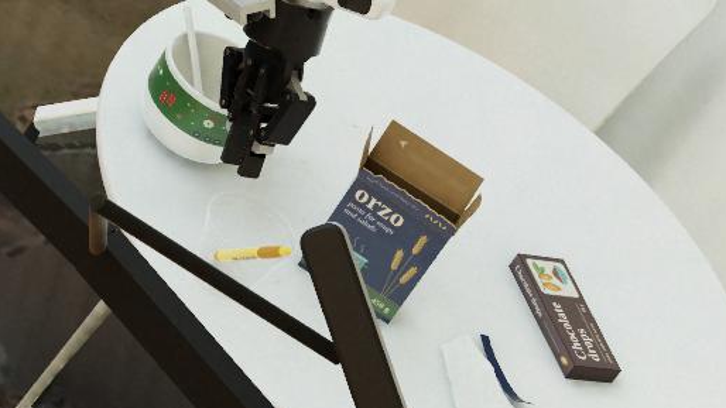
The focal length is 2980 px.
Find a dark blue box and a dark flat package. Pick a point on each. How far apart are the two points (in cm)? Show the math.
Dark blue box: at (417, 180), depth ≈ 283.9 cm
Dark flat package: at (575, 360), depth ≈ 296.1 cm
Gap in the image plane ≈ 23.7 cm
Depth gap = 296.1 − 283.9 = 12.2 cm
Distance = √(gap in the image plane² + depth gap²) = √(23.7² + 12.2²) = 26.7 cm
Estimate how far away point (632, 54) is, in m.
3.711
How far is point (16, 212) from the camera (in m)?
4.477
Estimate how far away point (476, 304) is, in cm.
298.2
